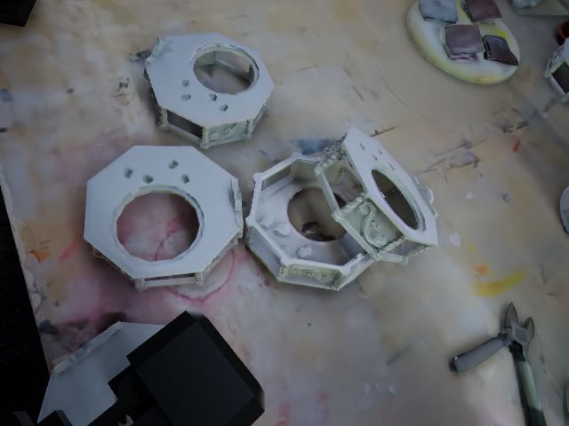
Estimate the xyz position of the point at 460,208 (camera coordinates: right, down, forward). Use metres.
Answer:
(0.191, -0.005, 0.415)

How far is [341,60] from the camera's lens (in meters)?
0.480

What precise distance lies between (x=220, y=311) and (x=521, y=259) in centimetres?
31.6

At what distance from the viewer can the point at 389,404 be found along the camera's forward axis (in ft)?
1.012

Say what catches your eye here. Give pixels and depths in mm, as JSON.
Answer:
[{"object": "small mauve square", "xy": [503, 52], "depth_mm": 524}, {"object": "cutting pliers", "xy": [464, 362], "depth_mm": 325}]

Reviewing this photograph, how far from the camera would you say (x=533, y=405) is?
0.326m

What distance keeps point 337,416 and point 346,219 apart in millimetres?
153

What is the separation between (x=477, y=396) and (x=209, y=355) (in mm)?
265

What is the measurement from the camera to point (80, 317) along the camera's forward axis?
289 mm

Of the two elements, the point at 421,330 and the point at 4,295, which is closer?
the point at 421,330

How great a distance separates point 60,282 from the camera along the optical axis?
0.973 ft

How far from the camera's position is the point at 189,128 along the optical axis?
386mm

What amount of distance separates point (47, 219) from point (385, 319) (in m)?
0.300

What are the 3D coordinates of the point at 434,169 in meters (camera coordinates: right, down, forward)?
(0.169, -0.049, 0.431)

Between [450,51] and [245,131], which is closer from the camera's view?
[245,131]

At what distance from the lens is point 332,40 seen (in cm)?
49.3

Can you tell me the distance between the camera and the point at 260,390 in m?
0.181

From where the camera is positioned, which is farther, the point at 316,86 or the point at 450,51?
the point at 450,51
